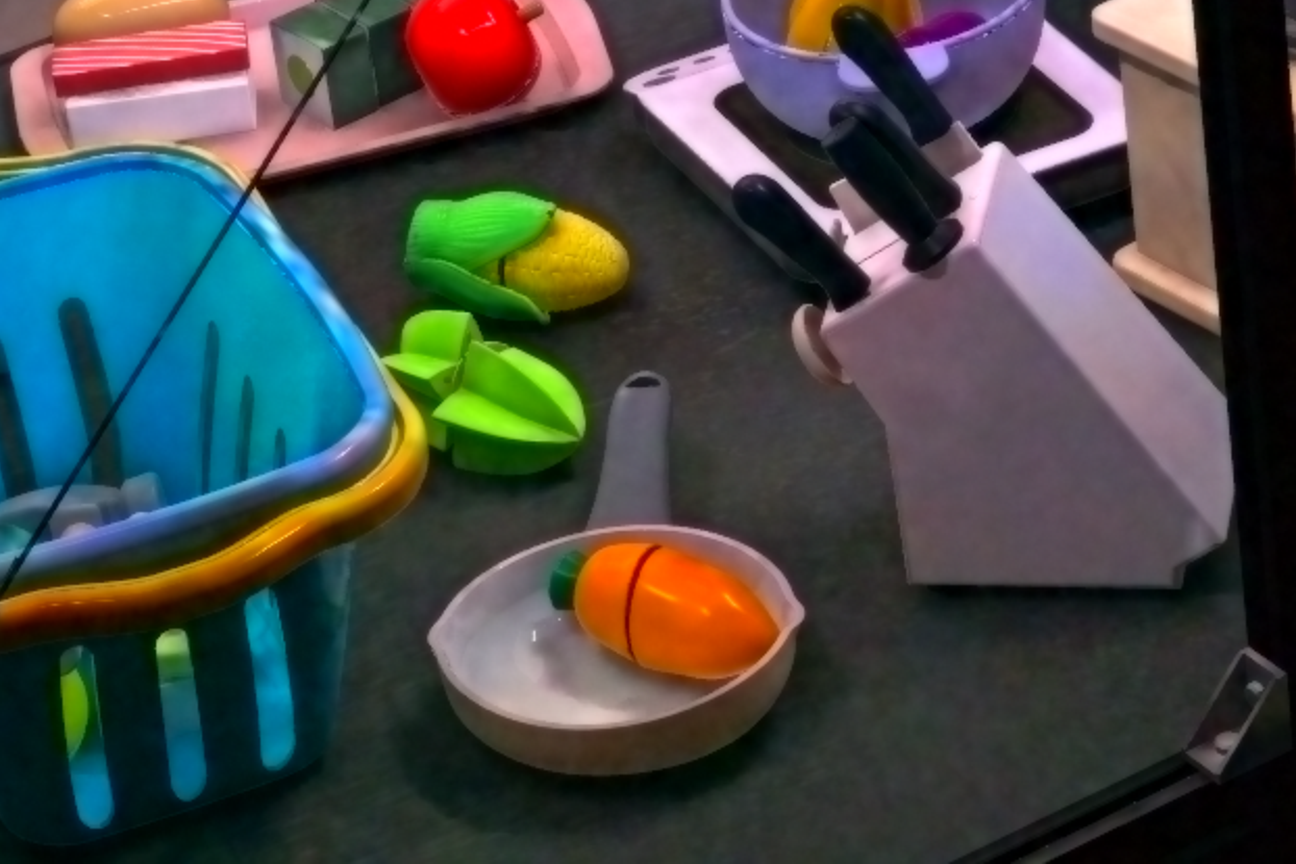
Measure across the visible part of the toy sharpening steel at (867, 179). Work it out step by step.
True span ~ 5.5 cm
Opposite edges: (825, 137), (945, 257)
Apparent span = sqrt((945 - 825)**2 + (257 - 137)**2) = 170 px
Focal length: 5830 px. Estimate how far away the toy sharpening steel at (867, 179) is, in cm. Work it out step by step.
Depth = focal length * true span / apparent span = 5830 * 5.5 / 170 = 188.6 cm
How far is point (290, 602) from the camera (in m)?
1.84
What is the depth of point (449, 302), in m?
2.15
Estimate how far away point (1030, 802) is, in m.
1.83
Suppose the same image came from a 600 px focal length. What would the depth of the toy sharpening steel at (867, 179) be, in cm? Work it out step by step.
Depth = focal length * true span / apparent span = 600 * 5.5 / 170 = 19.4 cm
